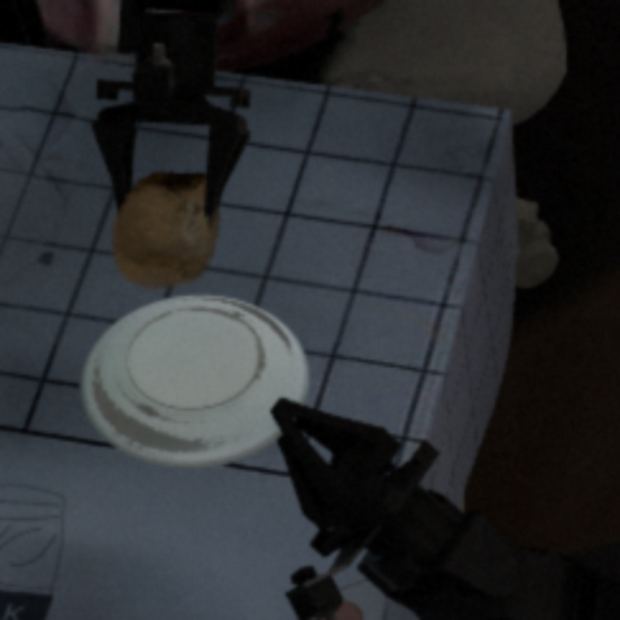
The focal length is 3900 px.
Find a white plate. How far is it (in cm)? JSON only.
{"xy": [233, 361], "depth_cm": 265.5}
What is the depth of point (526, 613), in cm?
265.1
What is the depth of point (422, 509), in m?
2.639
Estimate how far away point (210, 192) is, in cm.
275.1
